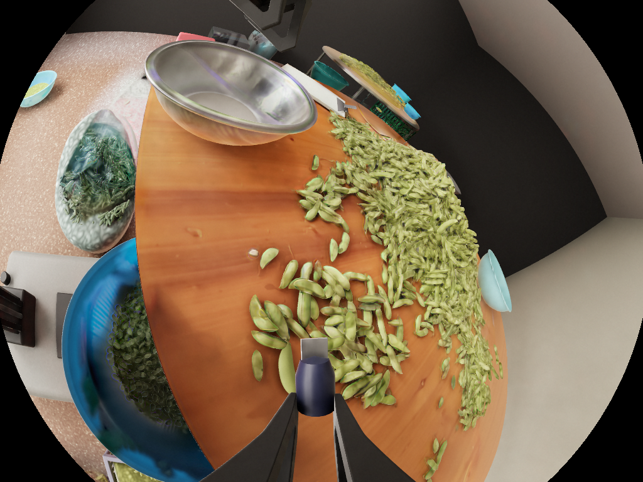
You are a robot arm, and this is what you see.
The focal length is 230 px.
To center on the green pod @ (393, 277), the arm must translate right.
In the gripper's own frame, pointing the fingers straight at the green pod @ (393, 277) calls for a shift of 10.8 centimetres to the right and 2.5 centimetres down.
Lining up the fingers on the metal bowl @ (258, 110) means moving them 10.1 centimetres to the left and 23.7 centimetres up.
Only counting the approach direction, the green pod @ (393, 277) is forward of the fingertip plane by 22.9 centimetres.
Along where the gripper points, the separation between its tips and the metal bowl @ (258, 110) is 28.8 centimetres.
